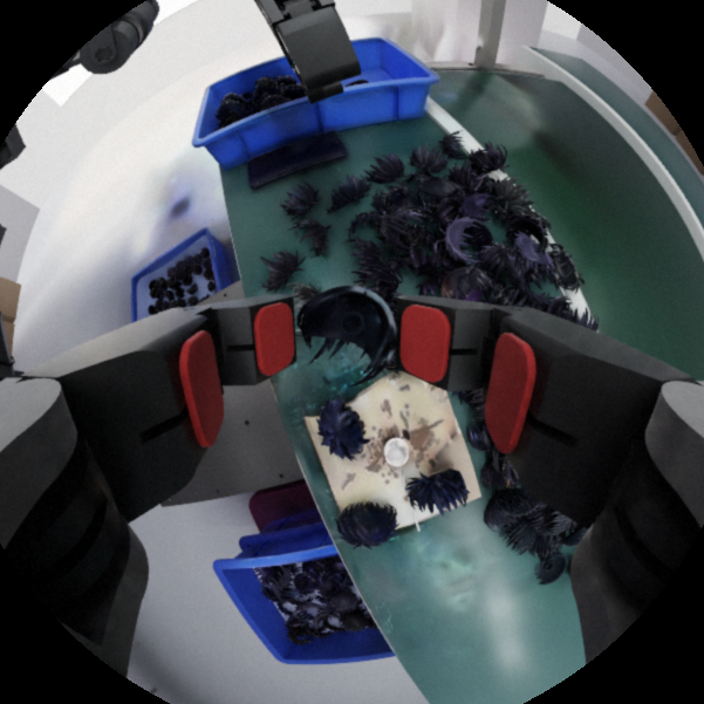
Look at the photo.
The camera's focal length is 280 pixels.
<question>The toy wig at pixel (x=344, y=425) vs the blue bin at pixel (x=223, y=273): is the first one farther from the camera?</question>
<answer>No</answer>
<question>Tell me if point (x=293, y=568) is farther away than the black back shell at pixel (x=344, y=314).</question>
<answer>Yes</answer>
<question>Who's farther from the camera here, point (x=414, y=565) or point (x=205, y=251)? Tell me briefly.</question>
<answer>Out of point (x=414, y=565) and point (x=205, y=251), the one further from the camera is point (x=205, y=251).</answer>
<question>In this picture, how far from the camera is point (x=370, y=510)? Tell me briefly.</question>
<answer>In this image, the depth of point (x=370, y=510) is roughly 25.1 centimeters.</answer>
